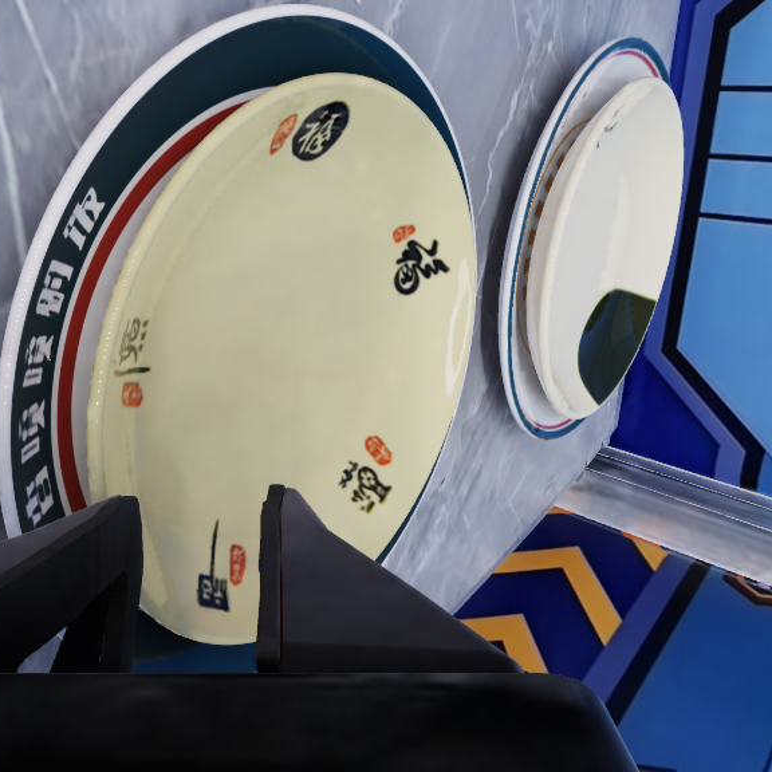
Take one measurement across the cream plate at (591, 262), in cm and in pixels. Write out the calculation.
Actual size ≈ 14.4 cm
Opposite edges: (560, 415), (645, 76)
Apparent size = √((645 - 560)² + (415 - 76)²) = 349 px
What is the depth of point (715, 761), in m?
0.378
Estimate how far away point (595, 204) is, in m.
0.351
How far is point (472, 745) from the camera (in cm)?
4.8
